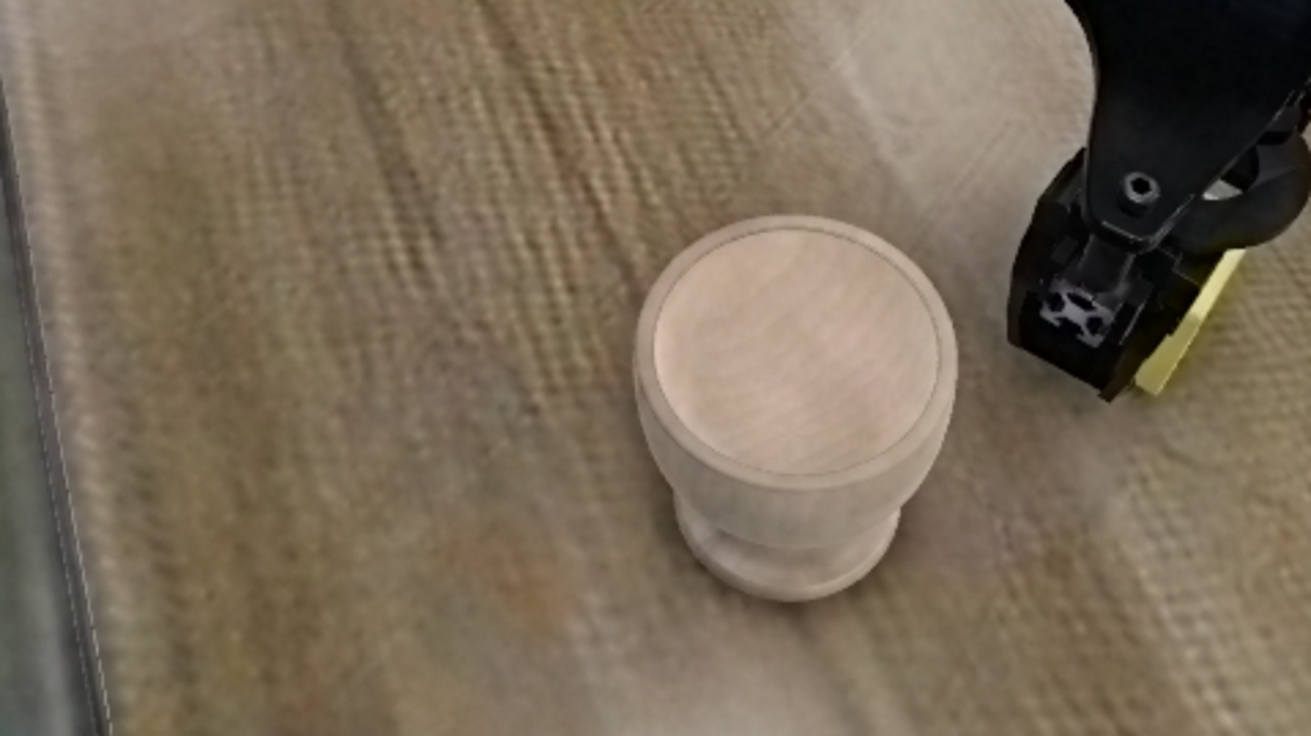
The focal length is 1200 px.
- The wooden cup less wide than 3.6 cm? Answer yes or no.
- No.
